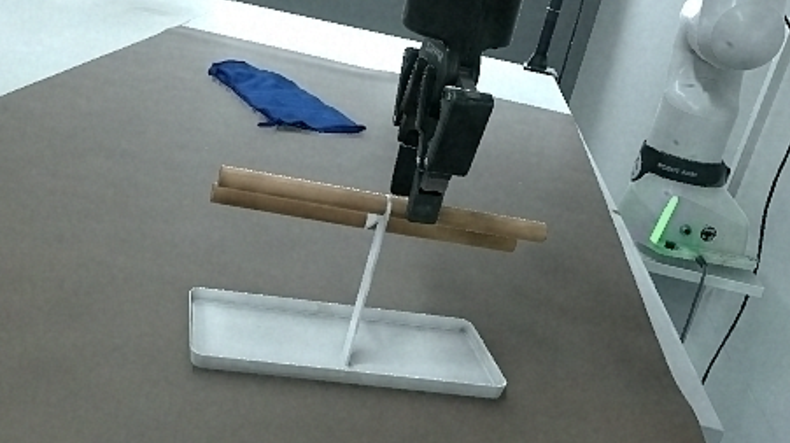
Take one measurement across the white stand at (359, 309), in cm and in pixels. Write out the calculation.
Physical size: about 14.1 cm
Opposite edges: (347, 383), (380, 194)
Apparent size = sqrt((380 - 347)^2 + (383 - 194)^2) = 192 px
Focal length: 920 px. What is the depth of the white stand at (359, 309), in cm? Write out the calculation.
Distance from the camera = focal length * physical size / apparent size = 920 * 14.1 / 192 = 67.6 cm
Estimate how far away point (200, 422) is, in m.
0.597
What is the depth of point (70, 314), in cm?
69.6
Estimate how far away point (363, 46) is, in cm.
204.5
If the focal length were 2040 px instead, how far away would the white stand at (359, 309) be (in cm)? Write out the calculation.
Distance from the camera = focal length * physical size / apparent size = 2040 * 14.1 / 192 = 149.8 cm
